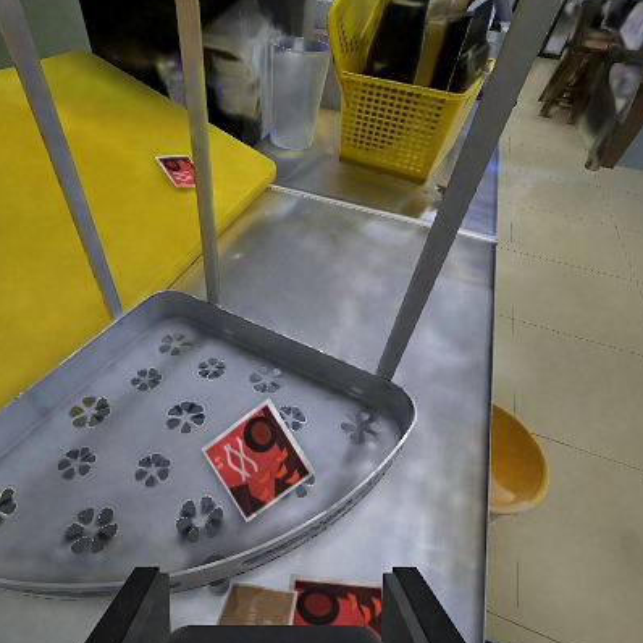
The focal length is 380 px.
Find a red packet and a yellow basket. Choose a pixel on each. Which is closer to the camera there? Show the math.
Red packet: at (264, 477), depth ≈ 24.1 cm
Yellow basket: at (404, 99), depth ≈ 55.6 cm
Comparison: 24.1 < 55.6
Answer: red packet
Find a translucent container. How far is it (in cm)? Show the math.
Location: (288, 104)
Opposite edges: (270, 93), (321, 93)
Apparent span = 321 - 270 = 51 px
Physical span ≈ 8.8 cm
Depth = focal length × physical span / apparent span = 380 × 8.8 / 51 = 65.6 cm
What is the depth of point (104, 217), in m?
0.407
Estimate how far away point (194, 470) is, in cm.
24.7
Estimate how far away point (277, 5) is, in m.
0.600
